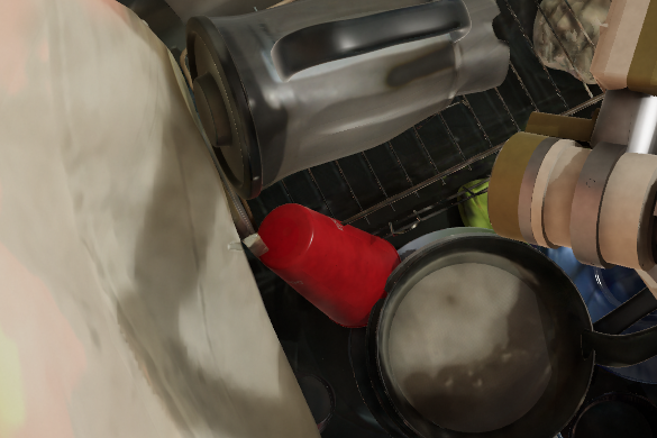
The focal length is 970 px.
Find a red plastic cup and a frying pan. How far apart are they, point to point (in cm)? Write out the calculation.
Red plastic cup: at (349, 285), depth ≈ 89.2 cm
Frying pan: at (514, 335), depth ≈ 91.7 cm
Gap in the image plane ≈ 16.3 cm
Depth gap = 91.7 − 89.2 = 2.5 cm
Distance = √(gap in the image plane² + depth gap²) = √(16.3² + 2.5²) = 16.5 cm
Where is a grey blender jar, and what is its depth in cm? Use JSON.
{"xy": [380, 60], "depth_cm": 82.1}
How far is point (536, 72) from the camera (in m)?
1.056
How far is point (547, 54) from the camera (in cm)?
102.4
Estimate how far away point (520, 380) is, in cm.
90.9
